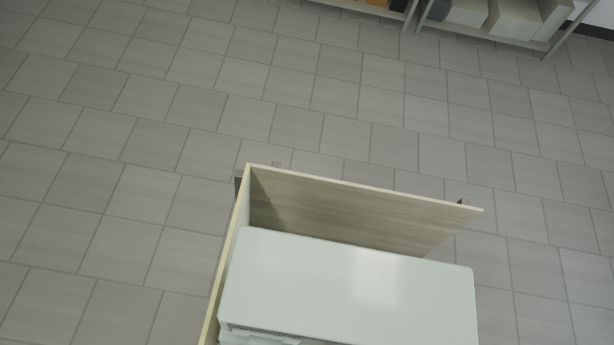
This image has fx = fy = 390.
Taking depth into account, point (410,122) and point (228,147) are 1.16 m apart.
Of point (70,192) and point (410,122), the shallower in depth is point (70,192).
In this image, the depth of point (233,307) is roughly 0.54 m.
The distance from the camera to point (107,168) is 2.07 m.
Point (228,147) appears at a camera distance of 2.24 m.
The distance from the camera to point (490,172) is 2.41 m.
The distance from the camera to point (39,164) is 2.03 m.
